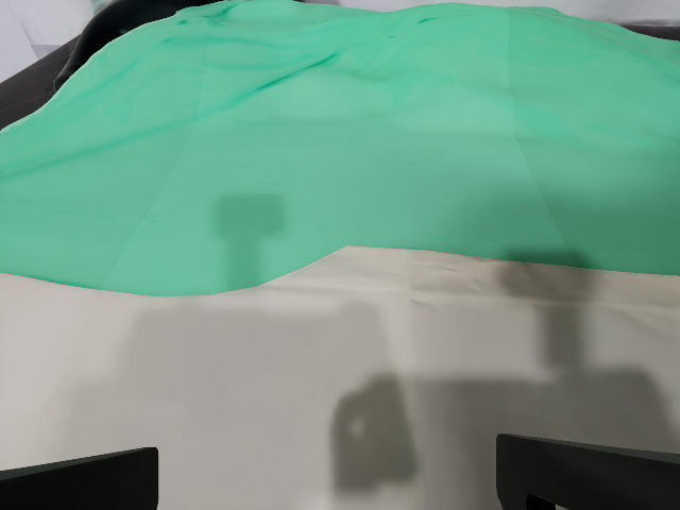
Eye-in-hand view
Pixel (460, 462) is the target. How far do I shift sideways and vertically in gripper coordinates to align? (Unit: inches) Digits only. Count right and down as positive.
(2.2, 1.6)

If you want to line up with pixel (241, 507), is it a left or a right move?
left

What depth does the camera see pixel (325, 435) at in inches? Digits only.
7.0

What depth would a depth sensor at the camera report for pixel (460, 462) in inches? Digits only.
6.7

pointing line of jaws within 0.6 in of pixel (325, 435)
No

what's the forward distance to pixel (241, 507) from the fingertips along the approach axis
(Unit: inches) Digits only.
2.7

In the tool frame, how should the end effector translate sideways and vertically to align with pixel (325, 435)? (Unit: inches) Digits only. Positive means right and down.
(-0.1, 1.3)

